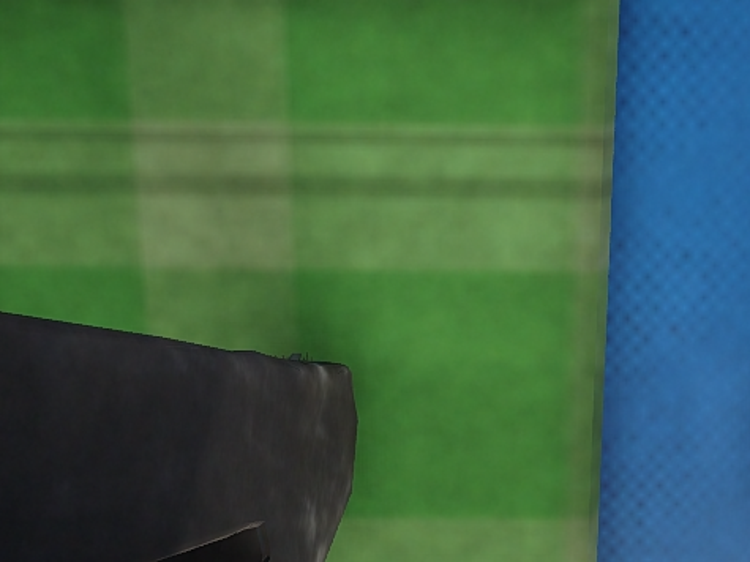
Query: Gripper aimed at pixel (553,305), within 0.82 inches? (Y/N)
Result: Y
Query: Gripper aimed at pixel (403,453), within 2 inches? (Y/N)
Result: Y
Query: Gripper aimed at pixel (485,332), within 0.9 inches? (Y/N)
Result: Y
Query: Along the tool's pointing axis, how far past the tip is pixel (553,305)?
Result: Along the gripper's pointing direction, pixel (553,305) lies ahead of the fingertips by 0.5 centimetres.
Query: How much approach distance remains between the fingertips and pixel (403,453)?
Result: The remaining forward travel before the fingers are even with pixel (403,453) is 0.5 centimetres.
